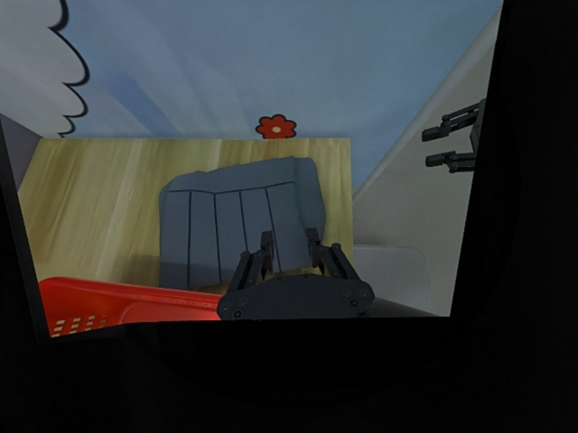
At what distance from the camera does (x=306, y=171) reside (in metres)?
0.356

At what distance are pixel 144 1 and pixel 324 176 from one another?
0.299 metres

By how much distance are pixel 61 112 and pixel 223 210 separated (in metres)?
0.316

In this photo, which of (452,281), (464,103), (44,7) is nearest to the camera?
(44,7)

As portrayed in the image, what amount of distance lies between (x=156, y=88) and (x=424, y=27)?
1.132 ft

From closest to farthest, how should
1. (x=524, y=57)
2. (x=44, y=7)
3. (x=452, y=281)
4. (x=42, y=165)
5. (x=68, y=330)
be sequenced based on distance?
(x=524, y=57)
(x=44, y=7)
(x=68, y=330)
(x=42, y=165)
(x=452, y=281)

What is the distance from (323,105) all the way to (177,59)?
0.685ft

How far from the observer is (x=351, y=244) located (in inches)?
13.25

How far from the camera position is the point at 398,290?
76.3 centimetres

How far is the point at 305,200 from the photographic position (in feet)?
1.124

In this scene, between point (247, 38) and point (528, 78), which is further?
point (247, 38)

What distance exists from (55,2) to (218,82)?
158 millimetres

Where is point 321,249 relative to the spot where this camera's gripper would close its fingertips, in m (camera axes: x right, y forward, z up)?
(0.024, -0.030, -0.009)

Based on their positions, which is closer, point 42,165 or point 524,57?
point 524,57

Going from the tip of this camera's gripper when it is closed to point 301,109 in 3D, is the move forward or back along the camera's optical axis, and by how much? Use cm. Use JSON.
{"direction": "forward", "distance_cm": 15.7}

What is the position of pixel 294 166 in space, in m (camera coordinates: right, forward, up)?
(0.010, 0.356, 0.087)

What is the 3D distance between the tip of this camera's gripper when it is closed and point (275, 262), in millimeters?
141

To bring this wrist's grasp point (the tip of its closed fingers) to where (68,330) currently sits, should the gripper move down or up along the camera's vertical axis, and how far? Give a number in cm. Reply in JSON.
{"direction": "down", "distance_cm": 12.5}

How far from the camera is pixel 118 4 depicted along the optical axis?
0.205 m

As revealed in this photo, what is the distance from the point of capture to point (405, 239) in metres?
1.073

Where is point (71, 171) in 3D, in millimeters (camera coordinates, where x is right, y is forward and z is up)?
(-402, 382, 83)

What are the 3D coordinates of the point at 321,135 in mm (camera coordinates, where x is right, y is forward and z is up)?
(65, 404, 158)

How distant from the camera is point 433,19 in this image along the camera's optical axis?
217 millimetres

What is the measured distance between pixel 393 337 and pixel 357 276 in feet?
0.395

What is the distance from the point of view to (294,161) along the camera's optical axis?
0.359 m

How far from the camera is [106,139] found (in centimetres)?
39.9

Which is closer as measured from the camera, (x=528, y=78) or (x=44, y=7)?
(x=528, y=78)
